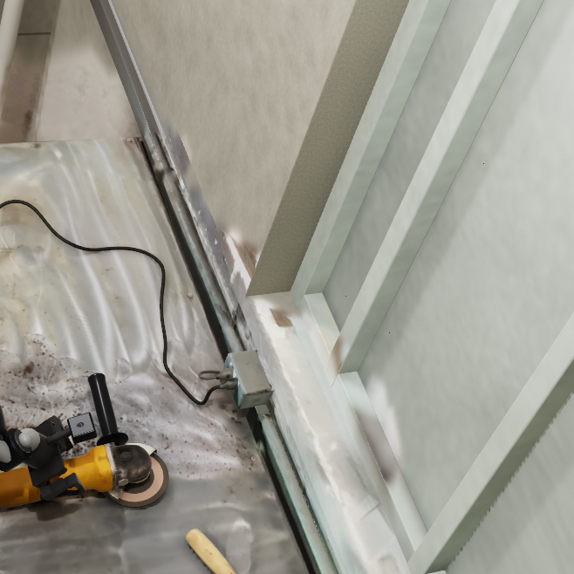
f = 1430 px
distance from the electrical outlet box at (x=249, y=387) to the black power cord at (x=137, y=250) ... 0.4 m
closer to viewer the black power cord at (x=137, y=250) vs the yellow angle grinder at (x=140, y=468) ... the yellow angle grinder
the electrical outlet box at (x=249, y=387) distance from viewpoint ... 2.7 m
